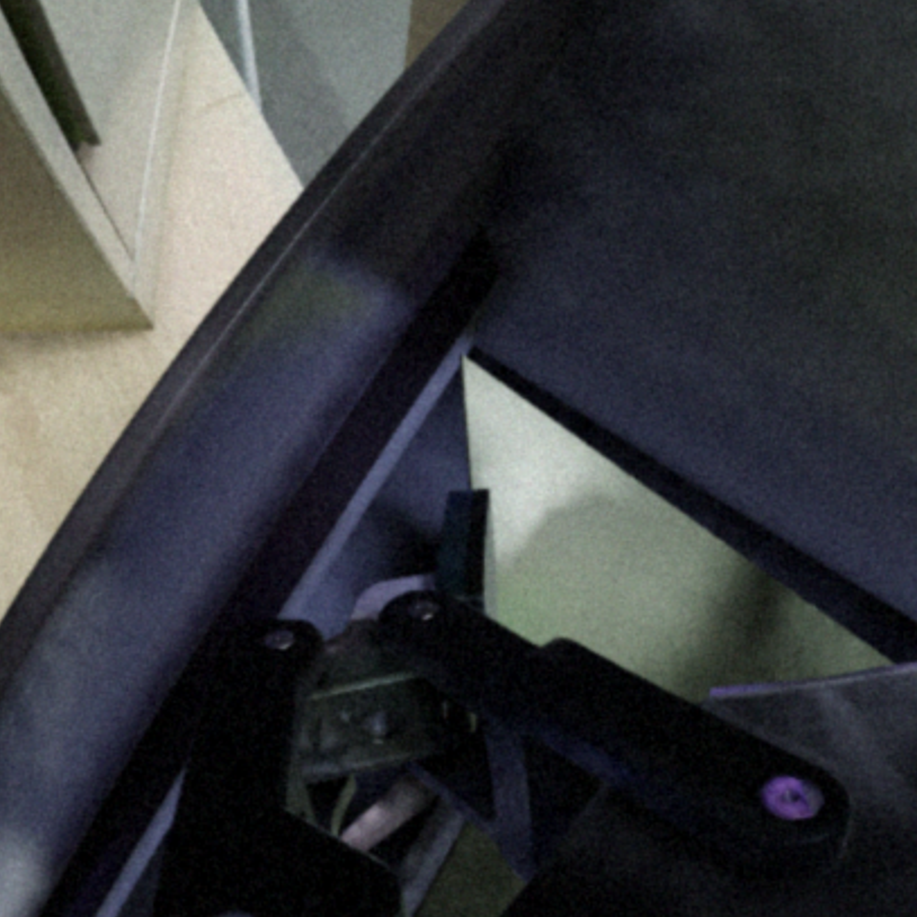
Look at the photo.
Could you work out the full three-part move from my fingertips to the spot at pixel (571, 303) (inches)?
left by 1 inch, up by 1 inch and forward by 3 inches
Tell the distance of the fingers tips to the spot at pixel (857, 370). Answer in inches.
approx. 2 inches
